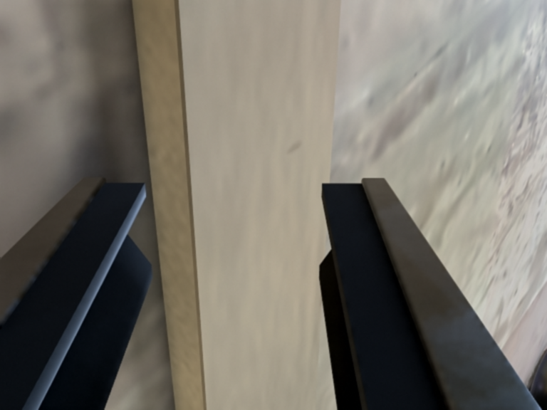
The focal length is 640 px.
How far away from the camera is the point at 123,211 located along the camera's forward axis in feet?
0.348

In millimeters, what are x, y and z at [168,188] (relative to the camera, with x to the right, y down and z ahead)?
(-25, -4, 149)

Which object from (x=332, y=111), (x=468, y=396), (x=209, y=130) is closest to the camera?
(x=468, y=396)

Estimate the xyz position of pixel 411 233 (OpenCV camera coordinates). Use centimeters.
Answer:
(2.1, 0.4, 9.6)

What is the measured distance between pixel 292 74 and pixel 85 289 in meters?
0.093

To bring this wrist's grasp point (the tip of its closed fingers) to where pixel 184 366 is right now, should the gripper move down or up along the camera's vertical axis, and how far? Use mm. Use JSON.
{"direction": "down", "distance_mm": 41}

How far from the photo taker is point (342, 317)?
0.334 ft

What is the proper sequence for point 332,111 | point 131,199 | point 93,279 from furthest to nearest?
point 332,111, point 131,199, point 93,279

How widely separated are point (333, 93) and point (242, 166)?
0.127ft

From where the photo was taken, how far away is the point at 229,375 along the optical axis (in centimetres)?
18.6

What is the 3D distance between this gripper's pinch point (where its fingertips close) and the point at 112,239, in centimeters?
3.2

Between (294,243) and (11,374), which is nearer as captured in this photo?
(11,374)

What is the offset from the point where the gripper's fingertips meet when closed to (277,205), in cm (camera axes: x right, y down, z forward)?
(0.9, -0.5, 5.1)

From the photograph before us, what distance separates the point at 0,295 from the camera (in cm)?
7.9

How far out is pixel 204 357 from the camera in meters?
0.172

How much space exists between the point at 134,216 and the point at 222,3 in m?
0.050

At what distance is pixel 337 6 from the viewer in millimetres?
164

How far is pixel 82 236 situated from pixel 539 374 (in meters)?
0.806

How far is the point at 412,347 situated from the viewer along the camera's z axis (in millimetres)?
70

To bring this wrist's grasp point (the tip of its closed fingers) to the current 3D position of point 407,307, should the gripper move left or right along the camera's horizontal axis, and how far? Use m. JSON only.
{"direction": "right", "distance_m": 0.024}

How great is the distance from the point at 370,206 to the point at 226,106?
5.0cm

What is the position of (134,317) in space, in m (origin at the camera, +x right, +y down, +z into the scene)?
(-0.024, 0.019, 0.110)

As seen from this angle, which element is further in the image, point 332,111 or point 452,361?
point 332,111

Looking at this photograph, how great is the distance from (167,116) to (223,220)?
32mm

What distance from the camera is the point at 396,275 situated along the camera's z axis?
0.280 feet

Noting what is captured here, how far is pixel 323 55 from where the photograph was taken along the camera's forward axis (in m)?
0.166
